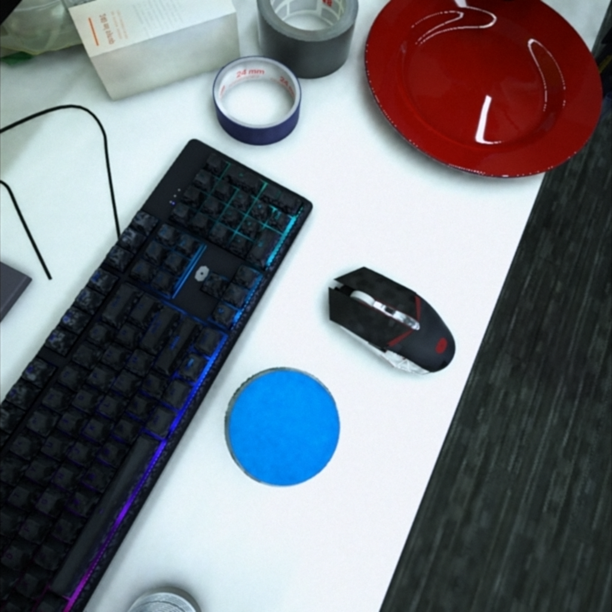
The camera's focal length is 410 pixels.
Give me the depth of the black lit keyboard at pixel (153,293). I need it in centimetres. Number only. 34.4
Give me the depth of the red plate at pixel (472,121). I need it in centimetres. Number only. 44.0
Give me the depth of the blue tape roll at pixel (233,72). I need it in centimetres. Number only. 41.3
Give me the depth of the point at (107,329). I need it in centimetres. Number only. 32.3
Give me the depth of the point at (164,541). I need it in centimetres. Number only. 31.5
